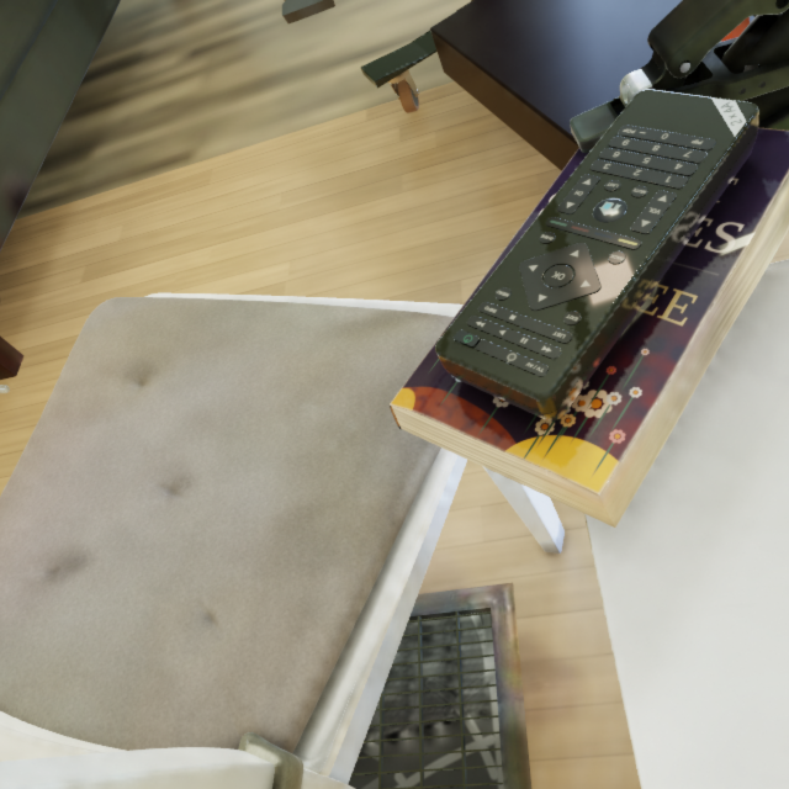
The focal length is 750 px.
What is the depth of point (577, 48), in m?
1.185
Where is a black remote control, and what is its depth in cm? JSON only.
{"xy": [506, 328], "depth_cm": 28.6}
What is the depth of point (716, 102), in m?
0.314
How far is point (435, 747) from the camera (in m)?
0.919
